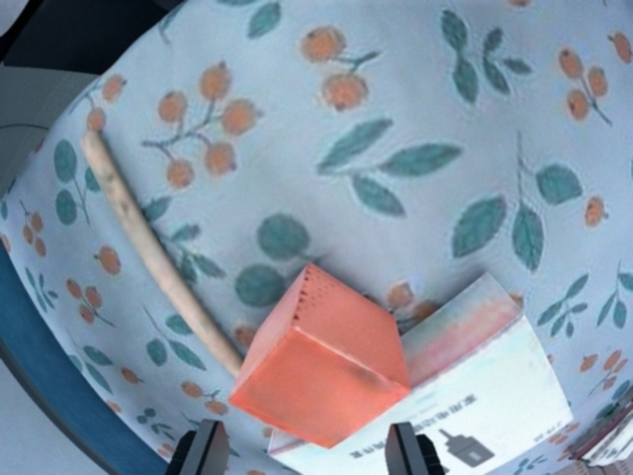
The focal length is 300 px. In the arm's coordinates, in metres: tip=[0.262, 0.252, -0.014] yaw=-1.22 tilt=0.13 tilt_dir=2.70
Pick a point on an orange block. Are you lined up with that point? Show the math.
Orange block: pixel (323, 353)
Where the gripper would land: (315, 380)
Error right in the picture ≈ 0.004 m
Error up in the picture ≈ 0.017 m
Picture right, in the arm's axes = (cos(yaw), sin(yaw)) = (cos(-1.22), sin(-1.22)) = (0.344, -0.939)
Picture up, in the arm's axes = (-sin(yaw), cos(yaw)) = (0.939, 0.344)
Move = error right × picture right + error up × picture up = 0.004 × (0.344, -0.939) + 0.017 × (0.939, 0.344) = (0.017, 0.002) m
Target = tip + move = (0.262, 0.252) + (0.017, 0.002) = (0.279, 0.254) m
Distance to move = √(0.017² + 0.002²) = 0.017 m
Lined up (within 0.02 m)? 0.017 < 0.02, so yes
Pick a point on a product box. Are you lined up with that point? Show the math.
Product box: pixel (432, 338)
Where the gripper would land: (315, 380)
Error right in the picture ≈ 0.067 m
Error up in the picture ≈ -0.011 m (as if seen from straight overhead; perspective puts the point's pixel above the landing spot)
Picture right, in the arm's axes = (cos(yaw), sin(yaw)) = (cos(-1.22), sin(-1.22)) = (0.344, -0.939)
Picture up, in the arm's axes = (-sin(yaw), cos(yaw)) = (0.939, 0.344)
Move = error right × picture right + error up × picture up = 0.067 × (0.344, -0.939) + (-0.011) × (0.939, 0.344) = (0.013, -0.067) m
Target = tip + move = (0.262, 0.252) + (0.013, -0.067) = (0.275, 0.185) m
Distance to move = √(0.013² + (-0.067)²) = 0.068 m
Lined up (within 0.02 m)? 0.068 ≥ 0.02, so no
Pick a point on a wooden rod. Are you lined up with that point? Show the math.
Wooden rod: pixel (211, 332)
Where the gripper would land: (315, 380)
Error right in the picture ≈ -0.078 m
Error up in the picture ≈ -0.022 m (as if seen from straight overhead; perspective puts the point's pixel above the landing spot)
Picture right, in the arm's axes = (cos(yaw), sin(yaw)) = (cos(-1.22), sin(-1.22)) = (0.344, -0.939)
Picture up, in the arm's axes = (-sin(yaw), cos(yaw)) = (0.939, 0.344)
Move = error right × picture right + error up × picture up = -0.078 × (0.344, -0.939) + (-0.022) × (0.939, 0.344) = (-0.047, 0.066) m
Target = tip + move = (0.262, 0.252) + (-0.047, 0.066) = (0.215, 0.318) m
Distance to move = √((-0.047)² + 0.066²) = 0.081 m
Lined up (within 0.02 m)? 0.081 ≥ 0.02, so no
